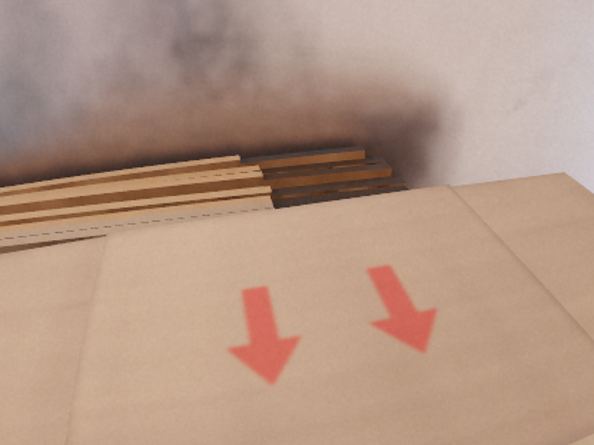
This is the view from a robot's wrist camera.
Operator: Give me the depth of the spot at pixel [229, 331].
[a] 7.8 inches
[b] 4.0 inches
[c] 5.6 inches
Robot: [c] 5.6 inches
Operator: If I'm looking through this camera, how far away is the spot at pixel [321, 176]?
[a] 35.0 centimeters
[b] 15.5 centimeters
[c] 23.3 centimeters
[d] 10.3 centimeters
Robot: [c] 23.3 centimeters
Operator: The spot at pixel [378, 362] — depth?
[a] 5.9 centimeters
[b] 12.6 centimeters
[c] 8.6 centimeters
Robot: [b] 12.6 centimeters
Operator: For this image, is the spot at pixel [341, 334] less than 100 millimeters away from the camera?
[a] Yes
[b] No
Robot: [b] No
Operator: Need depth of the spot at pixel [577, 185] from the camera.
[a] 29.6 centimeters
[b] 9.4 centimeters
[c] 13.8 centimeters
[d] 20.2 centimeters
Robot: [d] 20.2 centimeters
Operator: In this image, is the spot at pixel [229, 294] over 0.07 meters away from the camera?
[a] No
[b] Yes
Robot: [b] Yes
